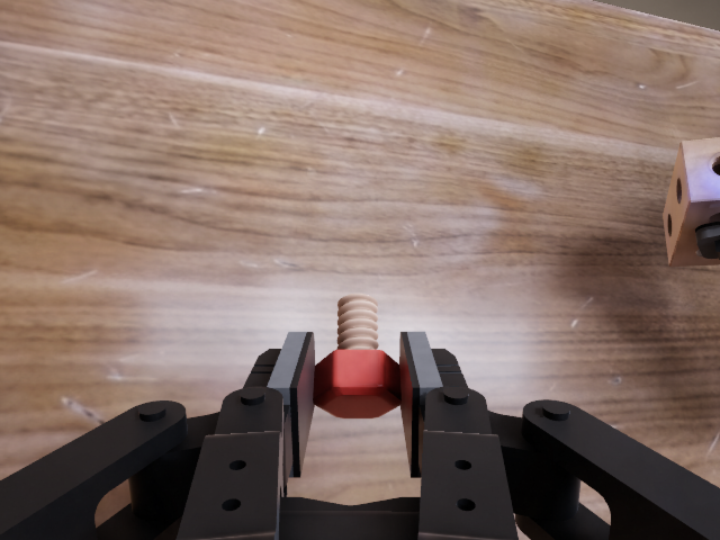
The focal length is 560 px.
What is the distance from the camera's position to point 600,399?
28.3cm

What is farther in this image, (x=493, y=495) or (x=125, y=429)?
(x=125, y=429)

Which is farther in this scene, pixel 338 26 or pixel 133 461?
pixel 338 26

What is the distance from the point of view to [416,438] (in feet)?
0.404

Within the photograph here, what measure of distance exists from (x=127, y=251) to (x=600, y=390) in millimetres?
235

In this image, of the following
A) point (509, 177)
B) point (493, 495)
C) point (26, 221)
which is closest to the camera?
point (493, 495)

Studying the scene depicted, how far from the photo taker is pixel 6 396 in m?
0.208

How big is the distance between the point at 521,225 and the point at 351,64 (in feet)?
0.412

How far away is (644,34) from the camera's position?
0.383 metres

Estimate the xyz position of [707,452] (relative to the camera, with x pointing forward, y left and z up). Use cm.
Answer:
(29.2, -18.0, -9.5)

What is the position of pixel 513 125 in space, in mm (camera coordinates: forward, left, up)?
(323, -88, 83)

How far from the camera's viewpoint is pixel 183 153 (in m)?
0.258

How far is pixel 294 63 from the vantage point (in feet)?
0.956

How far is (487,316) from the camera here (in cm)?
27.9

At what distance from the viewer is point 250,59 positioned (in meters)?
0.284

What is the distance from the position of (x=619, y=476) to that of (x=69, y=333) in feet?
0.670

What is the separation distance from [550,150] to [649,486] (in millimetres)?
269
